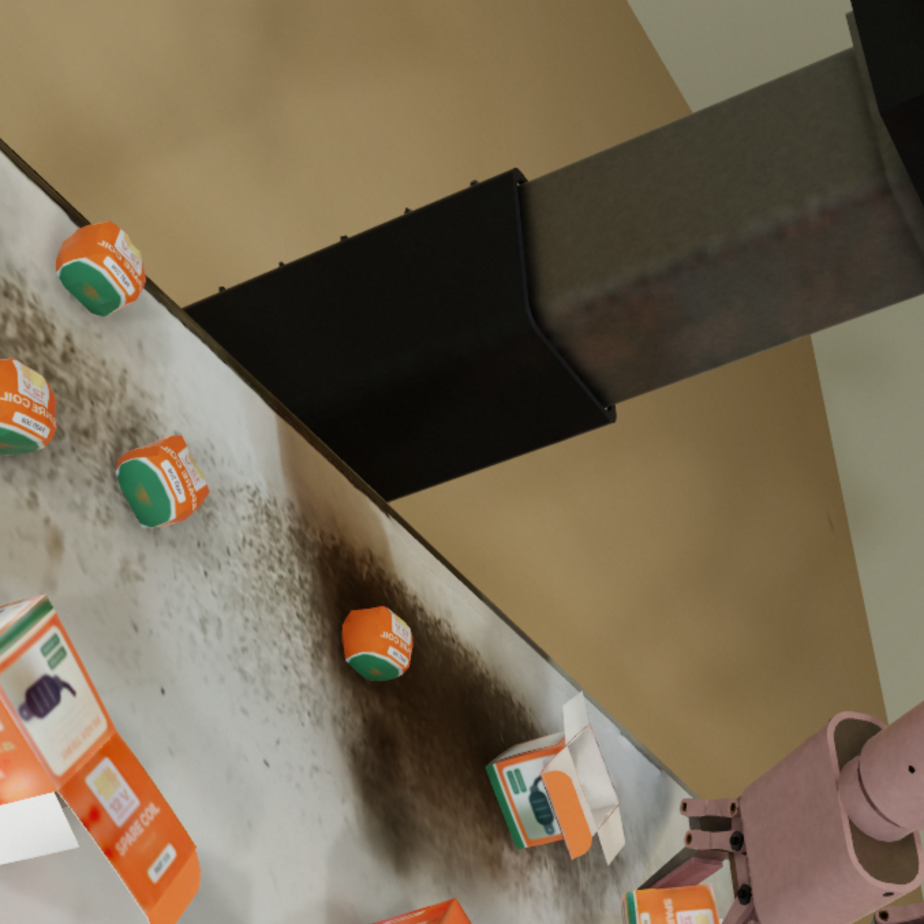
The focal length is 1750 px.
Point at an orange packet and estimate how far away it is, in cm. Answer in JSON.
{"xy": [172, 471], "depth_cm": 70.0}
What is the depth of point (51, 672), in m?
0.552
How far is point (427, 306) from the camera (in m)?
1.144
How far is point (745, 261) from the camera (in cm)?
107.5
